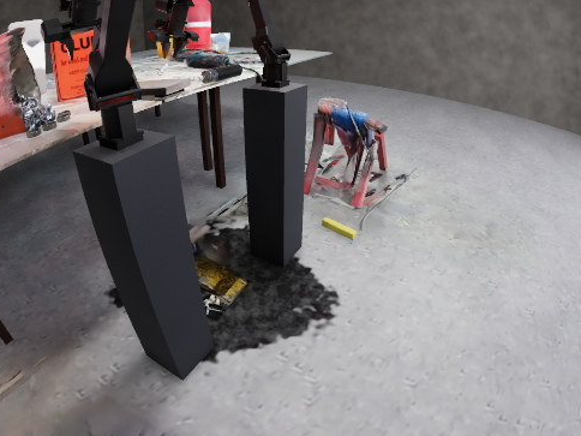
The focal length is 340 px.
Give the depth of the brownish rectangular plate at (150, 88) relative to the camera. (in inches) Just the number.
31.8

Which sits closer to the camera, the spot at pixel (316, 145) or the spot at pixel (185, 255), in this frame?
spot at pixel (185, 255)

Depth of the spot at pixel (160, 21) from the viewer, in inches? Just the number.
38.4

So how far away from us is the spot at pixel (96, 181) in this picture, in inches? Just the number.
20.5

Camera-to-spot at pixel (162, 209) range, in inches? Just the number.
23.6

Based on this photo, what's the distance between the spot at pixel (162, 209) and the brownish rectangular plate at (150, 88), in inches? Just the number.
16.1

